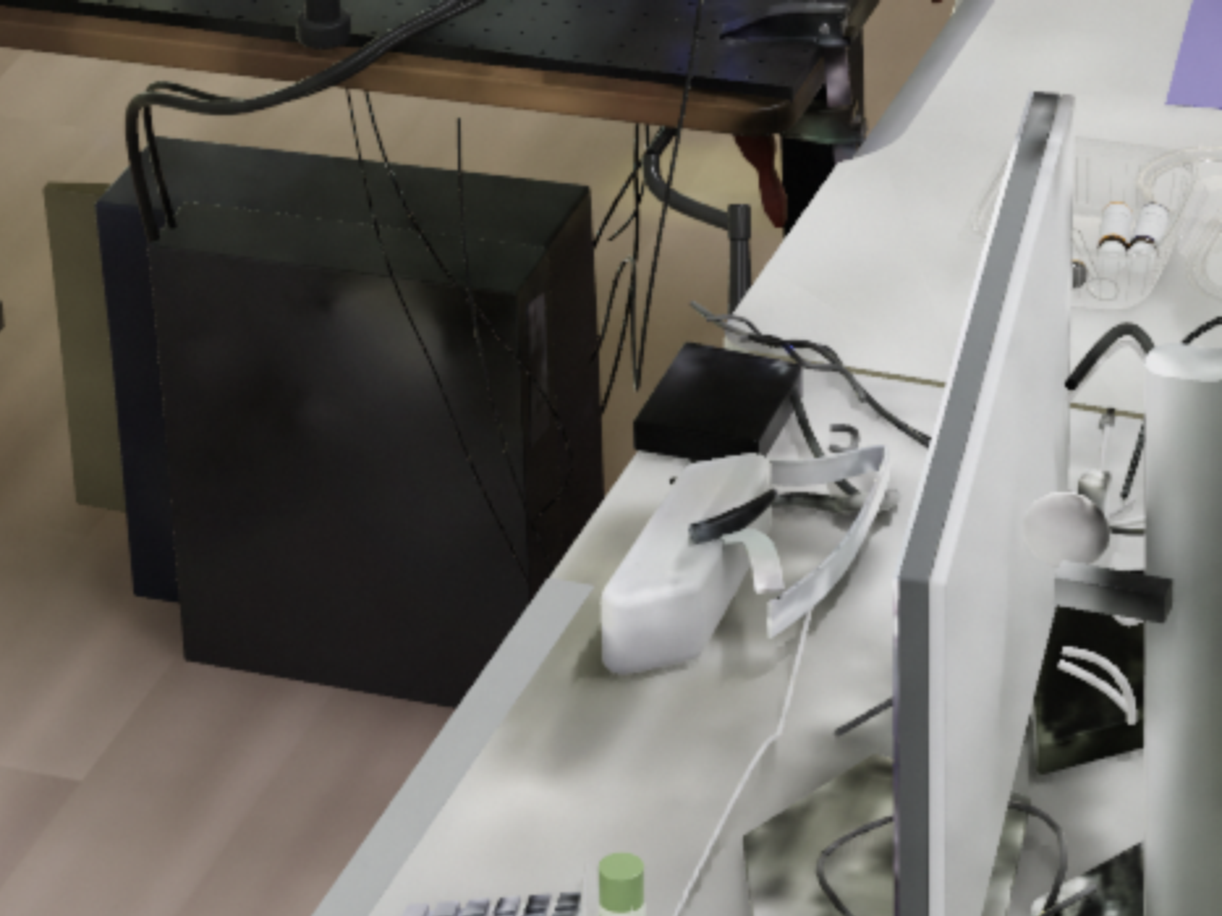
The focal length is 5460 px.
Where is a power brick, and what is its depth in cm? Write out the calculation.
Pixel: (744, 420)
Opposite edges: (651, 393), (787, 420)
Apparent span = sqrt((787 - 651)**2 + (420 - 393)**2) = 139 px
Real span ~ 10.2 cm
Depth = focal length * real span / apparent span = 5460 * 10.2 / 139 = 400.7 cm
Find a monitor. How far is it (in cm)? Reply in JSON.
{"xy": [979, 577], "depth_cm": 319.5}
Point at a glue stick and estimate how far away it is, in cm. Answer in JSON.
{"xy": [613, 901], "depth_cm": 338.3}
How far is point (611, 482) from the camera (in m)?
5.38
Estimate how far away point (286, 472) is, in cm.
498.5
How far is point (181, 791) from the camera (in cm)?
496.8
